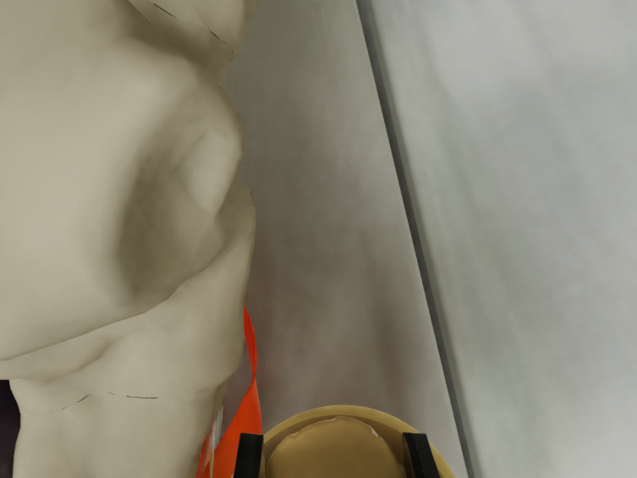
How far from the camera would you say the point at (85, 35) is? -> 16.6 cm
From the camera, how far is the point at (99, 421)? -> 28.0 cm
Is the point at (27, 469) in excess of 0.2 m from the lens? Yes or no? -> yes
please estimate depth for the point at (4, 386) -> 29.6 cm
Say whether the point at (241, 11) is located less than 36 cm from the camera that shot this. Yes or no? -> yes
